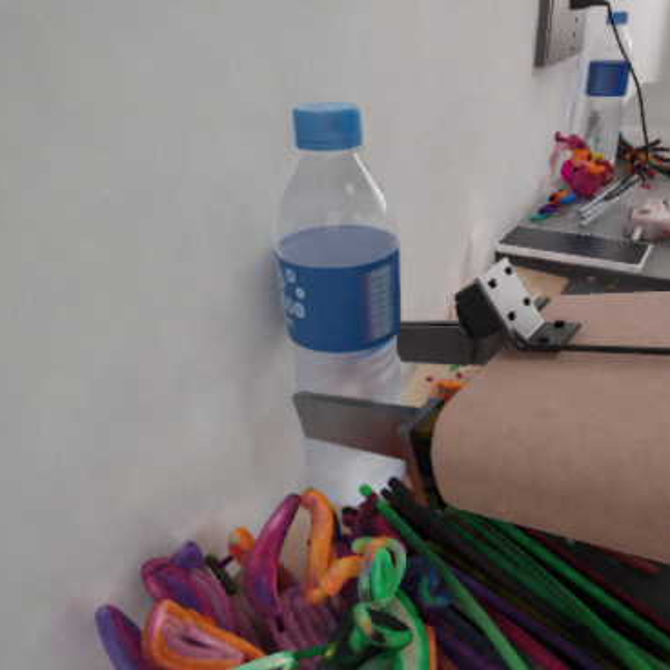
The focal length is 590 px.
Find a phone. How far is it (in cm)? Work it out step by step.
Pixel: (550, 241)
Edges: (501, 238), (646, 258)
Apparent size = √((646 - 501)² + (258 - 238)²) = 146 px
Physical size ≈ 16.1 cm
Distance = focal length × physical size / apparent size = 590 × 16.1 / 146 = 65.1 cm
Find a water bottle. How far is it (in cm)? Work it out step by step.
Pixel: (341, 348)
Edges: (278, 280), (400, 273)
Apparent size = √((400 - 278)² + (280 - 273)²) = 122 px
Physical size ≈ 6.1 cm
Distance = focal length × physical size / apparent size = 590 × 6.1 / 122 = 29.5 cm
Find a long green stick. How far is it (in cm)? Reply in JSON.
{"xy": [485, 621], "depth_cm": 25.2}
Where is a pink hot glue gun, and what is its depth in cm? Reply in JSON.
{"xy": [643, 224], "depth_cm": 68.6}
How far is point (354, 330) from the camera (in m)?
0.292
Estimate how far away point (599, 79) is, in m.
0.891
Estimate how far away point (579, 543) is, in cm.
33.4
